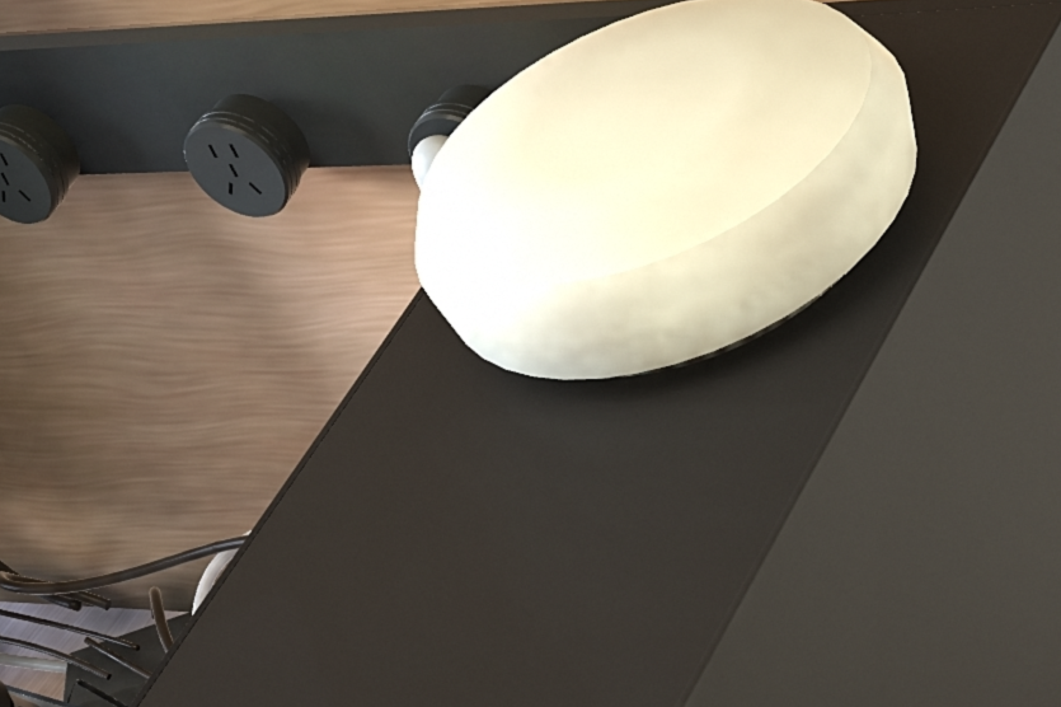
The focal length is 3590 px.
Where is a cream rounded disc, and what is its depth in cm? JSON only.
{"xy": [560, 248], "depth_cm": 119.8}
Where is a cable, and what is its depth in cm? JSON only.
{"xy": [153, 566], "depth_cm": 185.5}
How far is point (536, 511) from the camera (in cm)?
118.4
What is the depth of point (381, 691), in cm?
113.7
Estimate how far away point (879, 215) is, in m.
1.210
